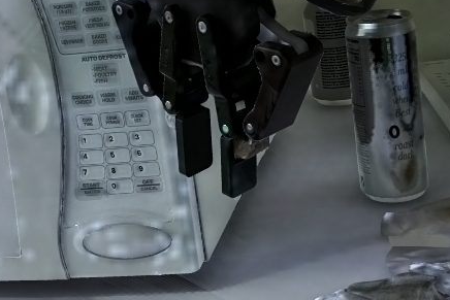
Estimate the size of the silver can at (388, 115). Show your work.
True size ~ 16.1 cm
Edges: (378, 9), (397, 201)
Size in pixels = sqrt((397 - 378)**2 + (201 - 9)**2) = 193 px
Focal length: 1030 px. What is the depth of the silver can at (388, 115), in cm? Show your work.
Depth = focal length * true size / size in pixels = 1030 * 16.1 / 193 = 85.9 cm
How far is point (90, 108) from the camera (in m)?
0.72
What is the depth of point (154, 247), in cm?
74.0
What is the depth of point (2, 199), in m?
0.75
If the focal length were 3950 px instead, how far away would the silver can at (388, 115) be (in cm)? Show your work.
Depth = focal length * true size / size in pixels = 3950 * 16.1 / 193 = 329.5 cm
